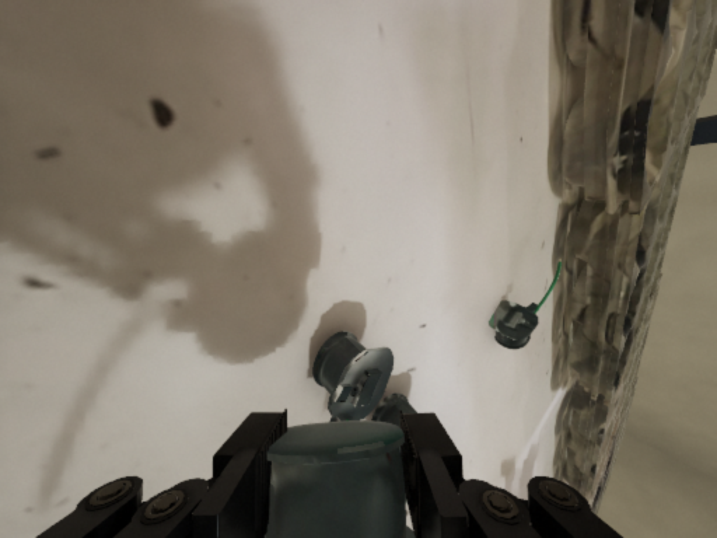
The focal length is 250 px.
### What's the depth to the point at <272, 507>?
Estimated at 50 millimeters.

### How far into the scene is the point at <587, 100>, counting from the camera?
Around 224 millimeters.

### Give me the range from the camera to the dark flanged cylinder seen at <347, 374>.
Looks like 103 millimeters.

### Tell me: the point at <492, 502> or the point at <668, 83>, which is nearer the camera?
Looks like the point at <492, 502>.

